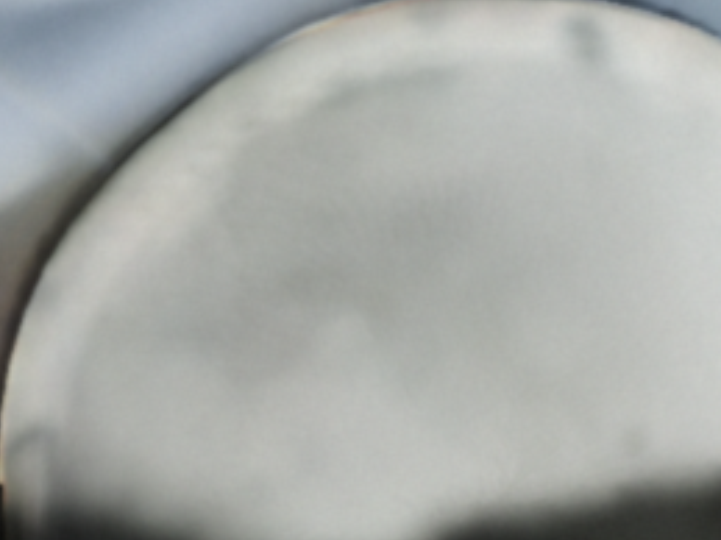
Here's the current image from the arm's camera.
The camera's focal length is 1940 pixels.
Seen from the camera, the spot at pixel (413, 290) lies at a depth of 7 inches.
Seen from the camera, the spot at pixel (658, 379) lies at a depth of 7 inches.
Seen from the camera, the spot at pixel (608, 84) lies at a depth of 7 inches.
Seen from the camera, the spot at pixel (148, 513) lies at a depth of 7 inches.
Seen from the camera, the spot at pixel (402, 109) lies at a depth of 7 inches.
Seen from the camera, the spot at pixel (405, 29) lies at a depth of 7 inches.
